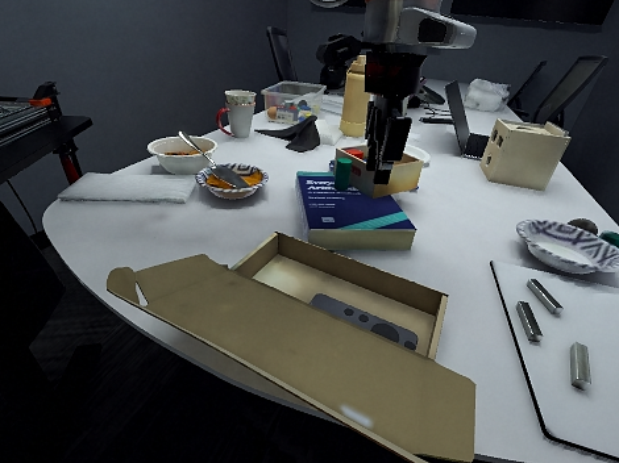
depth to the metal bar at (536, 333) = 0.376m
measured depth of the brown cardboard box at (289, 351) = 0.267m
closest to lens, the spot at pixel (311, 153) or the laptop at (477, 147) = The spot at pixel (311, 153)
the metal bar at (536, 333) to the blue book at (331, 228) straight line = 0.302m
